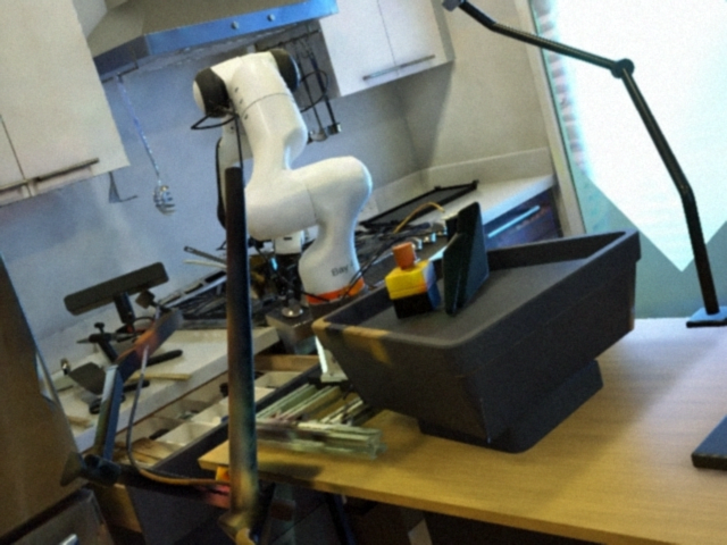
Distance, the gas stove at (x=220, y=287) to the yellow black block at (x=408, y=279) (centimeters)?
149
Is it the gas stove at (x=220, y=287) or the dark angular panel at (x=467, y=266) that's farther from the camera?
gas stove
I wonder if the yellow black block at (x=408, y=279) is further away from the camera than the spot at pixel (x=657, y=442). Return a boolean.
True
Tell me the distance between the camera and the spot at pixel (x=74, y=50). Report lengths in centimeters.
228
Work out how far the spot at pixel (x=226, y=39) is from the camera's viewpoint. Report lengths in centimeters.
251
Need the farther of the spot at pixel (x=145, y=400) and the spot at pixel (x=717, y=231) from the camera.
spot at pixel (x=717, y=231)
